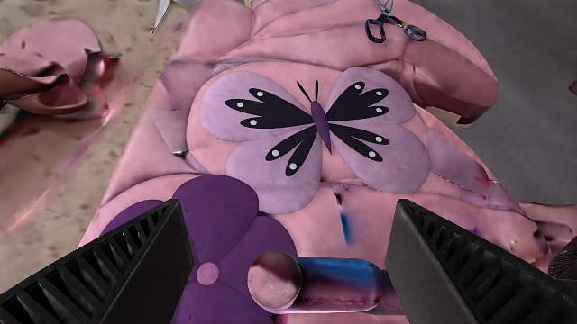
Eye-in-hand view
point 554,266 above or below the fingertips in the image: Below
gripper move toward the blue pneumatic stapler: 3 cm right, 10 cm down, 6 cm forward
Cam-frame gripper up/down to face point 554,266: Down
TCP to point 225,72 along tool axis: 43 cm
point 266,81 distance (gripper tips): 41 cm
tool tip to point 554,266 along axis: 10 cm
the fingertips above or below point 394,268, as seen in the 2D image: Above
